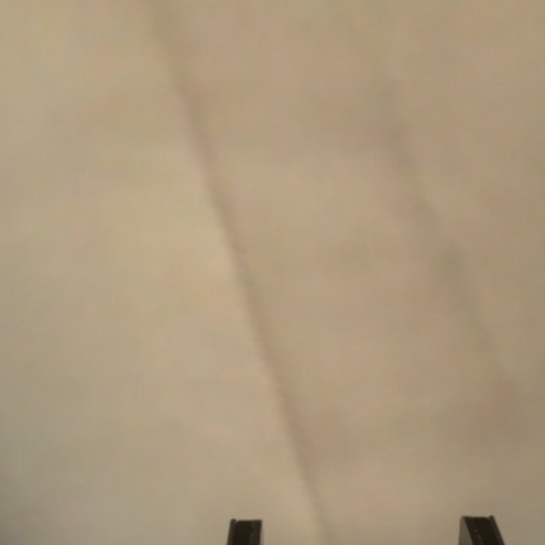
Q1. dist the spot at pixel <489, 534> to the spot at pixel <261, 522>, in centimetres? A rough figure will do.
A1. 5 cm

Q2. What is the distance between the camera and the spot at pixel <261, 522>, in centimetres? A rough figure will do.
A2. 14 cm

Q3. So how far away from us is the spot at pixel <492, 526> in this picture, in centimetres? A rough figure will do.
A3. 13 cm

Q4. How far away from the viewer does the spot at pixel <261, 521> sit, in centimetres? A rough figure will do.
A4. 14 cm

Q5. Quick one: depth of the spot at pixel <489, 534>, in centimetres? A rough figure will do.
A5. 13 cm

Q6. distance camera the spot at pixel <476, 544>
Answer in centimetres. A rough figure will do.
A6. 13 cm

